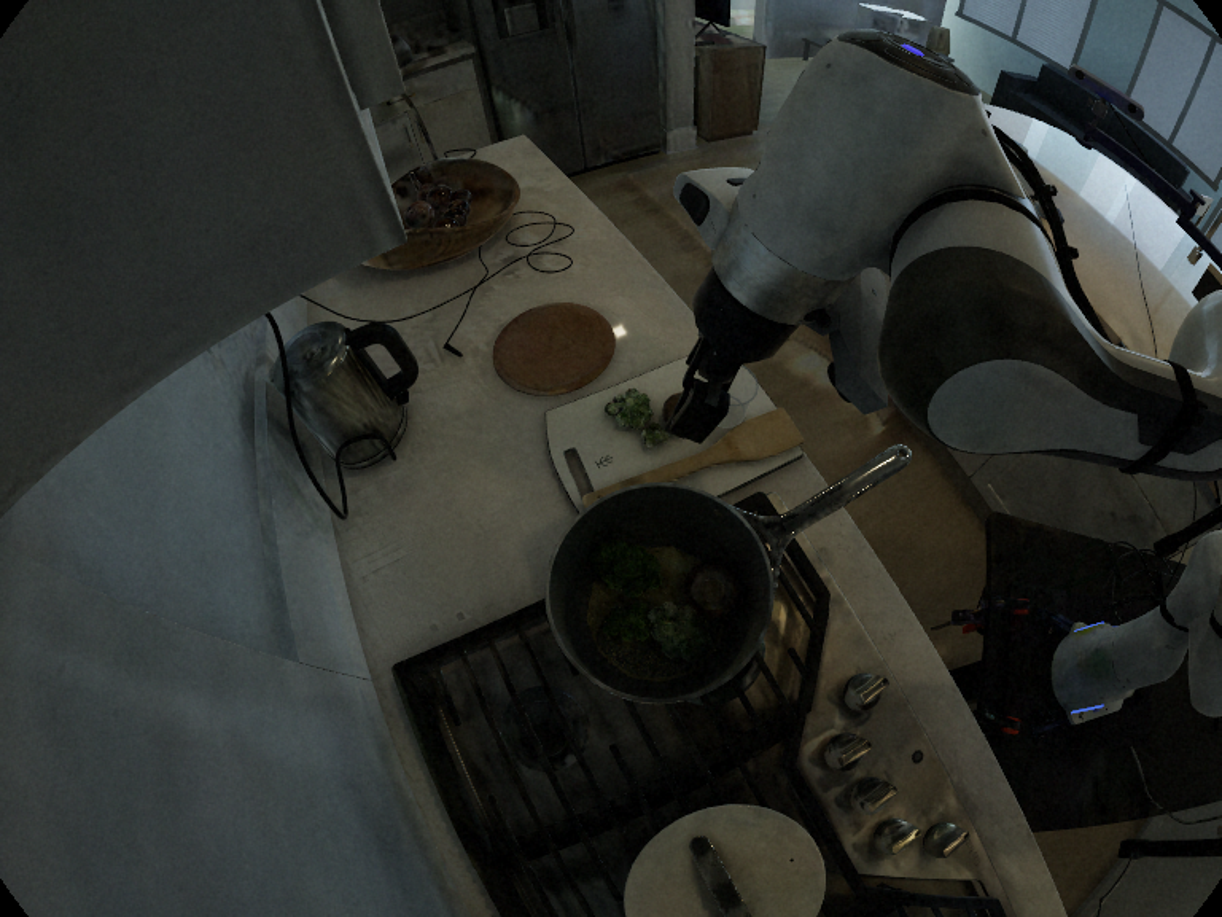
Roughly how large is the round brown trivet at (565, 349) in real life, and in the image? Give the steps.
Actual size ≈ 18.9 cm
Opposite edges: (493, 349), (613, 349)
Size in the image = 613 − 493 = 120 px
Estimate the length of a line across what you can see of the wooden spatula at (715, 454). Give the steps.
Actual size ≈ 30.0 cm
Opposite edges: (582, 504), (794, 425)
Size in the image = √((794 − 582)² + (504 − 425)²) = 226 px
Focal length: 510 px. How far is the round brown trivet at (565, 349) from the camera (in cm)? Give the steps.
Depth = focal length × actual size ÷ size in the image = 510 × 18.9 ÷ 120 = 80.3 cm
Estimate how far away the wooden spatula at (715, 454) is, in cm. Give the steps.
Depth = focal length × actual size ÷ size in the image = 510 × 30.0 ÷ 226 = 67.7 cm
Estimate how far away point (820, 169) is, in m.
0.20
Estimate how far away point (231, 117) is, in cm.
9.4
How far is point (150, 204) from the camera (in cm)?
9.7
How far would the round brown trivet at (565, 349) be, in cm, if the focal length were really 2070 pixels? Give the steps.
Depth = focal length × actual size ÷ size in the image = 2070 × 18.9 ÷ 120 = 326.0 cm
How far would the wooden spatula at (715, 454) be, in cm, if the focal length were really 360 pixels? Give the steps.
Depth = focal length × actual size ÷ size in the image = 360 × 30.0 ÷ 226 = 47.8 cm
